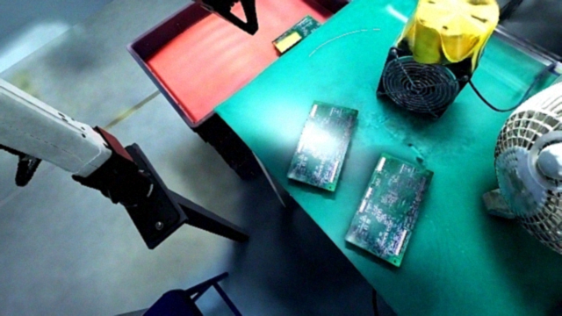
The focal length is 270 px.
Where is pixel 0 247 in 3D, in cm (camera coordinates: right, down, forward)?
(-138.8, 44.1, 134.4)

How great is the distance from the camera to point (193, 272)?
3.861ft

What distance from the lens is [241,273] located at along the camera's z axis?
1150 mm

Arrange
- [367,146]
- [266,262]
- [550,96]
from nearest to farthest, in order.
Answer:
[550,96] < [367,146] < [266,262]

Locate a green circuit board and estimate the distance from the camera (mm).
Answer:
[401, 183], 445 mm

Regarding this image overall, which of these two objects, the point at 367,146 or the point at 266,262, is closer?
the point at 367,146

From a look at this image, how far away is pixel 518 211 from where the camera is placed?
32.6 cm

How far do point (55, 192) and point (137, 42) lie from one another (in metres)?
1.037

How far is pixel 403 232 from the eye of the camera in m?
0.416

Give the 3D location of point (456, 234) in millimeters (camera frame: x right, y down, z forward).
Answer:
(272, 119, 421)

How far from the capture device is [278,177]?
495mm

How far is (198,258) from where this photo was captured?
3.927ft

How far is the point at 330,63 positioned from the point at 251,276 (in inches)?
36.46

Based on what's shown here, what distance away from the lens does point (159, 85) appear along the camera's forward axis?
0.814 metres

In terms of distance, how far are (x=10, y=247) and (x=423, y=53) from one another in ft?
6.215

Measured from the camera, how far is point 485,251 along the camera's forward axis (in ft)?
1.337

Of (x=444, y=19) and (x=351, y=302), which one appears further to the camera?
(x=351, y=302)

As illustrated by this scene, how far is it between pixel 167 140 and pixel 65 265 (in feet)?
2.429

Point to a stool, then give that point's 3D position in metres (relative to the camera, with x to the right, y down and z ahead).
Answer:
(178, 306), at (-0.268, 0.390, 0.712)
